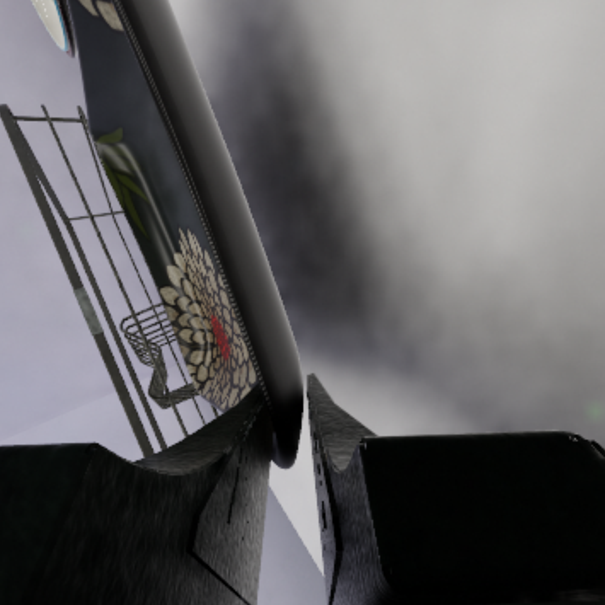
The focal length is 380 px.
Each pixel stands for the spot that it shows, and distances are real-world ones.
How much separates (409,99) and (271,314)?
68 millimetres

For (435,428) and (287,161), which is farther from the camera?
(287,161)

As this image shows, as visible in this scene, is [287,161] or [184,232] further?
[184,232]

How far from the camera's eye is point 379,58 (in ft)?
0.35

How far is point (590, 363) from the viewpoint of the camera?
0.08 metres

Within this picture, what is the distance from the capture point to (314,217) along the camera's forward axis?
0.541 feet

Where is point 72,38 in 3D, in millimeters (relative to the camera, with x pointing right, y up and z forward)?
(-214, 244, 379)

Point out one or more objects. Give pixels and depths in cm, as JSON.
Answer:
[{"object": "black square plate", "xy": [157, 125], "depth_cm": 19.0}, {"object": "wire dish rack", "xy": [14, 133], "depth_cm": 35.1}]

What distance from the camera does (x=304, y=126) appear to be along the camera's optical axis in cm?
14.8

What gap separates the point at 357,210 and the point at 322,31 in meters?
0.05

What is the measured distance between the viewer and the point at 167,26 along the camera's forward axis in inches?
4.45

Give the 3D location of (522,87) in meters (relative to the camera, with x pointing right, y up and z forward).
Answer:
(0.043, 0.041, 0.077)

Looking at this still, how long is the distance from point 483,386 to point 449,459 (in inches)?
3.75

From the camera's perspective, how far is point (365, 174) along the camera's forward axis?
12.7 cm

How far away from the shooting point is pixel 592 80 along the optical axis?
6.7 cm

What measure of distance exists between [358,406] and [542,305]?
0.12 meters

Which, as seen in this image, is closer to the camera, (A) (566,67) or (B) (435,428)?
(A) (566,67)

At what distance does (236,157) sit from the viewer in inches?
8.56
